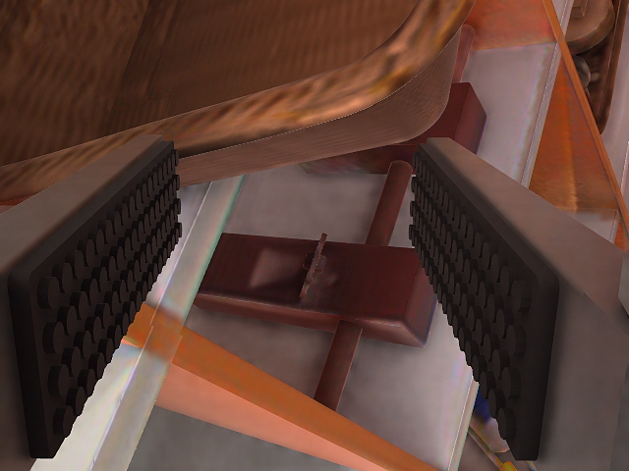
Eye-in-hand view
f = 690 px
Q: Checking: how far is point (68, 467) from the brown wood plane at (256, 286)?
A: About 0.35 m, straight-line.
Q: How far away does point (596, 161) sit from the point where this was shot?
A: It's 0.75 m away.
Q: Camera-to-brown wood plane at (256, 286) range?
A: Roughly 0.59 m.
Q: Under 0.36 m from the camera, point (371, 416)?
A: No
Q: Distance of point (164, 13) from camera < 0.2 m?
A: No
